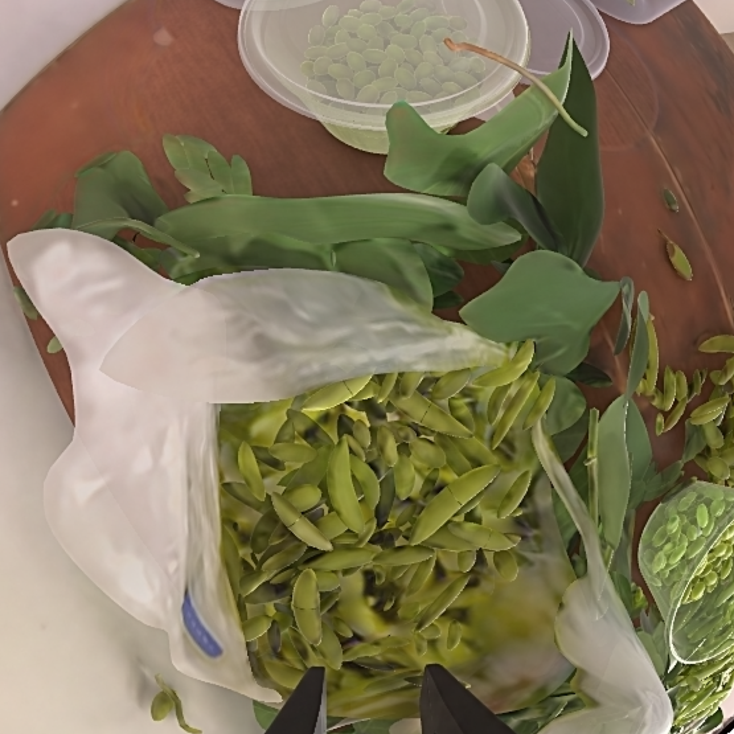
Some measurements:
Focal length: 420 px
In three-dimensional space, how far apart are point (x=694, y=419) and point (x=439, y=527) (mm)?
169 mm
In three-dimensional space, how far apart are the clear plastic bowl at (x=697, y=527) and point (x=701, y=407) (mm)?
69 mm
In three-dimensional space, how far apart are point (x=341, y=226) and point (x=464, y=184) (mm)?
50 mm
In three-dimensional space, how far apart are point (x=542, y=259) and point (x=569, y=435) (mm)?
105 mm
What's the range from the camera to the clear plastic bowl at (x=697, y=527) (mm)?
162 mm
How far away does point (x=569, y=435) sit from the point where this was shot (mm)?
195 mm
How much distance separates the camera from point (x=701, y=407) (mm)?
189 mm
